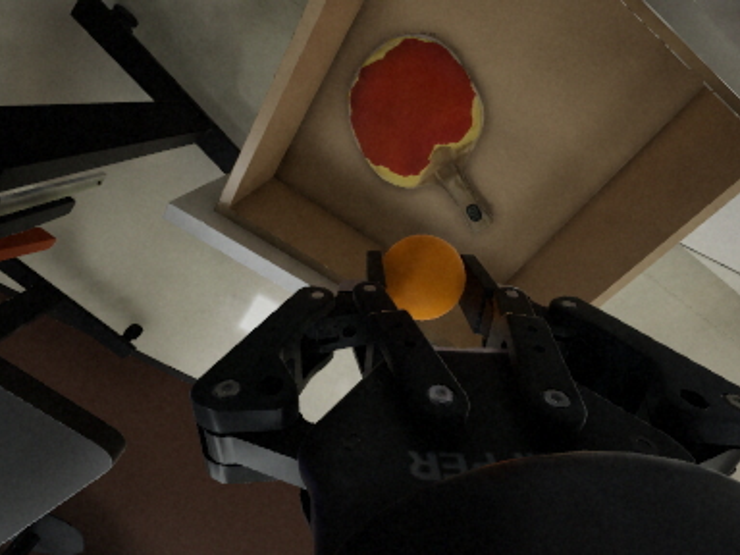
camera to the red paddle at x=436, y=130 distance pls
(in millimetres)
425 millimetres
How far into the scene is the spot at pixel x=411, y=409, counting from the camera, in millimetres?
77 millimetres
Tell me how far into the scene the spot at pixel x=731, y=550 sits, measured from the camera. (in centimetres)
3.3 centimetres
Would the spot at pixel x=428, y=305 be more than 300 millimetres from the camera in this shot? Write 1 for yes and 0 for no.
0
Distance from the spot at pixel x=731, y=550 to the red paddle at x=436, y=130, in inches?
17.5 inches
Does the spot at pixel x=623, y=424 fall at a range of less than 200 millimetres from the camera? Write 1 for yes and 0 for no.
1
